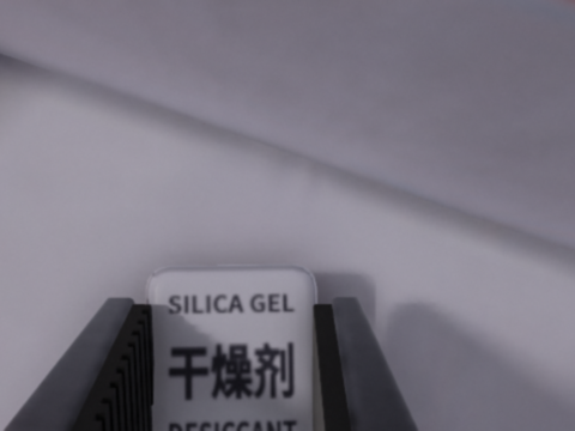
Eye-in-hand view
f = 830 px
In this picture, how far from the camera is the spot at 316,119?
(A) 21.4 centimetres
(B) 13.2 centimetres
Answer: (B)
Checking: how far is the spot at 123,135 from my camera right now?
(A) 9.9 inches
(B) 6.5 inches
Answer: (B)
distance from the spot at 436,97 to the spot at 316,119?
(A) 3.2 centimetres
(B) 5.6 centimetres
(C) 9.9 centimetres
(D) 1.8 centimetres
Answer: (A)
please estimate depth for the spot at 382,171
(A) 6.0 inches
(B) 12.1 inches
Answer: (A)
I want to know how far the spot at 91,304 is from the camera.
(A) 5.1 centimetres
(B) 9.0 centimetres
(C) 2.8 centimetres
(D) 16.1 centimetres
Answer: (D)
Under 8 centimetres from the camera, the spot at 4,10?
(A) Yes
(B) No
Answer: (B)
